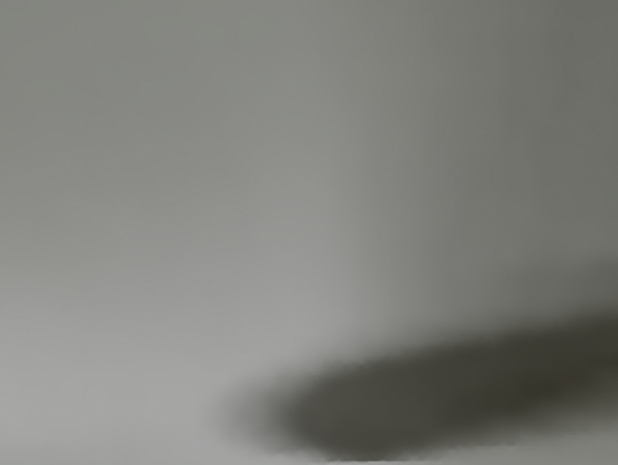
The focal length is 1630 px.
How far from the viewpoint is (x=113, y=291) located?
0.484 feet

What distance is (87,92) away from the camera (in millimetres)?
121

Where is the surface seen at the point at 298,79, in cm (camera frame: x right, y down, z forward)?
(-0.1, -1.1, 12.0)

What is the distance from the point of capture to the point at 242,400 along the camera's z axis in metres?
0.17

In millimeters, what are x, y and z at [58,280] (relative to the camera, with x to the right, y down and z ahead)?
(-23, 4, 146)

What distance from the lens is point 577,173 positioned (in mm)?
130

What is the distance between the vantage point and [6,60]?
11.8 cm

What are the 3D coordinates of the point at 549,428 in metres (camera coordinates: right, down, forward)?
(0.025, 0.020, 0.171)

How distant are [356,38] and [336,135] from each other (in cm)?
1.2

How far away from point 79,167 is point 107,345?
0.03 metres

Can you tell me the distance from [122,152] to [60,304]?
0.087ft

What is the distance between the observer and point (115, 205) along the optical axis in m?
0.14

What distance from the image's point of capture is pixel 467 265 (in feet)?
0.47

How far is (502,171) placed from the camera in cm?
13.0

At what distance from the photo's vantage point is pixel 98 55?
117 mm
